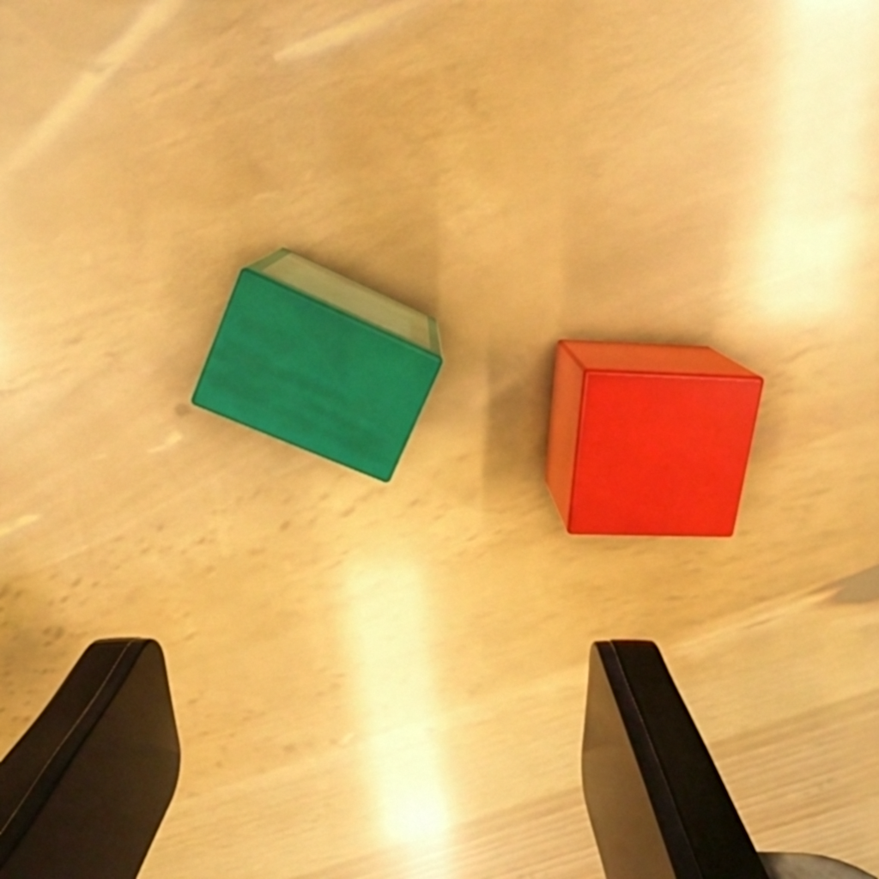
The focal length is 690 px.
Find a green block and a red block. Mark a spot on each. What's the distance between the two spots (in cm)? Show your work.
Green block: pixel (276, 336), depth: about 12.1 cm
Red block: pixel (670, 430), depth: about 14.1 cm
Difference in the image plane: about 7.7 cm
Depth difference = 14.1 - 12.1 = 2.0 cm
Distance = sqrt(difference in the image plane^2 + depth difference^2) = sqrt(7.7^2 + 2.0^2) = 8.0 cm
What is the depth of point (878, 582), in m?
0.190
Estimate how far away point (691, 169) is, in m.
0.150
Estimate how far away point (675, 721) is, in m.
0.067
